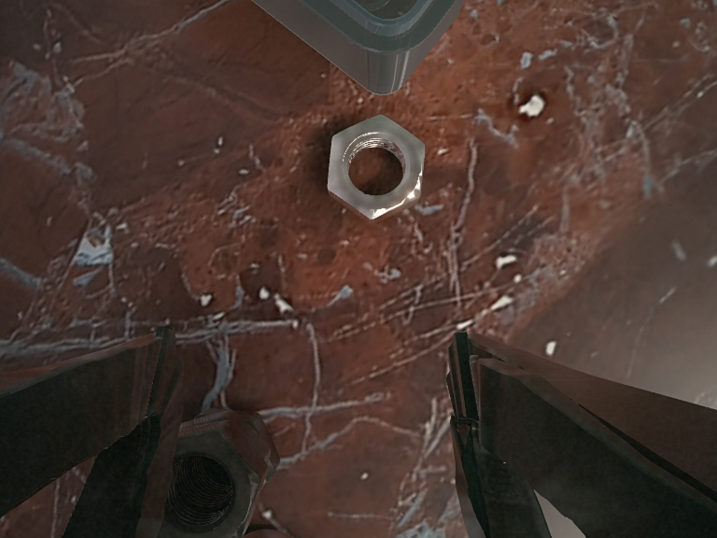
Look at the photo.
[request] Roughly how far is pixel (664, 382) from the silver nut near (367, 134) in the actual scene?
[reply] 0.100 meters.
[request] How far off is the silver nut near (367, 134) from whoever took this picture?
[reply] 0.164 meters.
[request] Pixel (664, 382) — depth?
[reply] 0.172 meters.
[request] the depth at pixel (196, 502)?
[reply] 0.149 meters.
